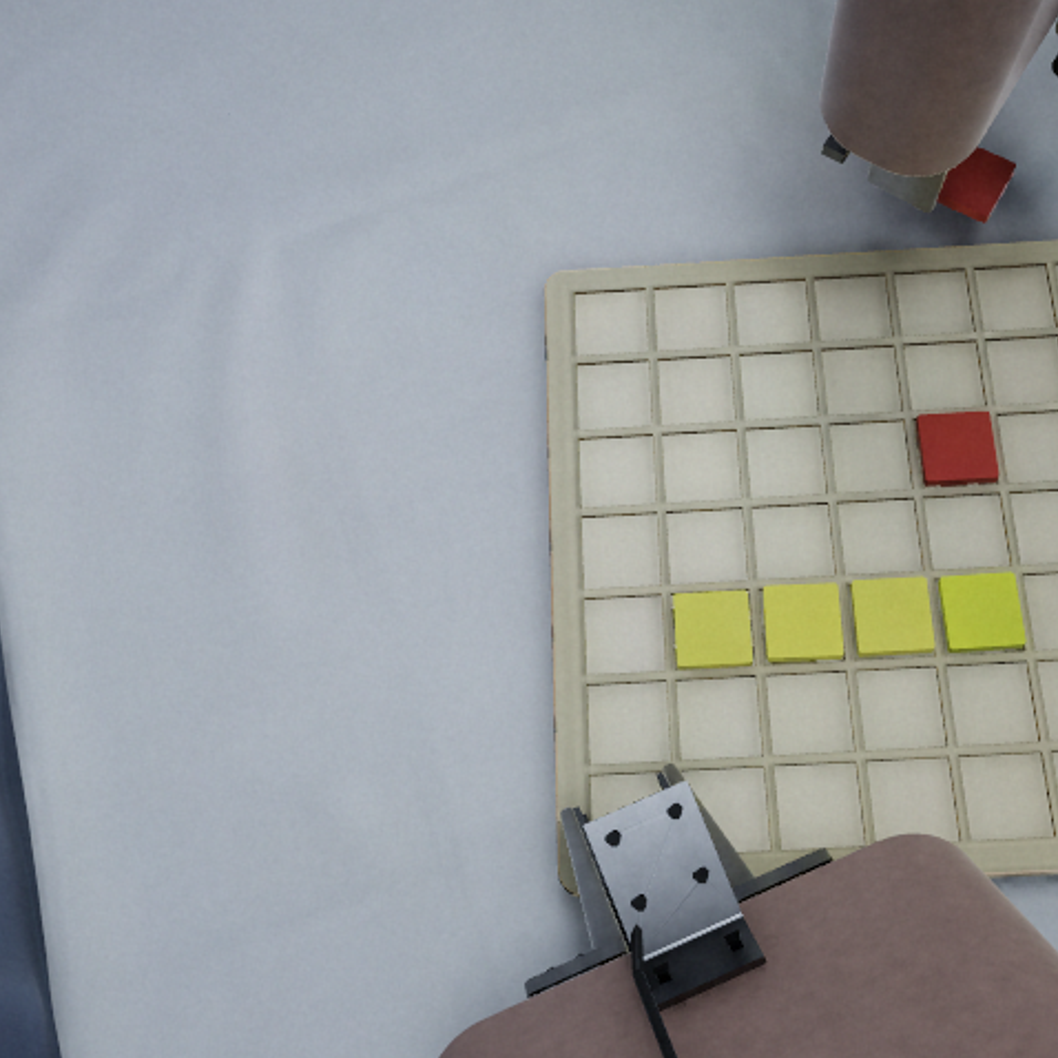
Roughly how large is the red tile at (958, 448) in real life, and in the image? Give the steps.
Actual size ≈ 2.7 cm
Edges: (918, 451), (995, 446)
Size in the image = √((995 − 918)² + (451 − 446)²) = 77 px
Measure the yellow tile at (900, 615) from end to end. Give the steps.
Actual size ≈ 2.6 cm
Edges: (854, 619), (931, 613)
Size in the image = √((931 − 854)² + (619 − 613)²) = 77 px
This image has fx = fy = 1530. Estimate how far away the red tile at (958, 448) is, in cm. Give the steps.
Depth = focal length × actual size ÷ size in the image = 1530 × 2.7 ÷ 77 = 53.6 cm
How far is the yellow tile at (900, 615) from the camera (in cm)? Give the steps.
Depth = focal length × actual size ÷ size in the image = 1530 × 2.6 ÷ 77 = 51.7 cm
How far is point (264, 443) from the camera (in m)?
0.553
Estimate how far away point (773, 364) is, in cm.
55.1
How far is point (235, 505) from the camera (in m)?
0.543
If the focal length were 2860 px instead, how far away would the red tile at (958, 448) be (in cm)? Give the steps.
Depth = focal length × actual size ÷ size in the image = 2860 × 2.7 ÷ 77 = 100.3 cm
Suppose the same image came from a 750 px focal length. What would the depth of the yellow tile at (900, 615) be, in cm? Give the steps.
Depth = focal length × actual size ÷ size in the image = 750 × 2.6 ÷ 77 = 25.3 cm
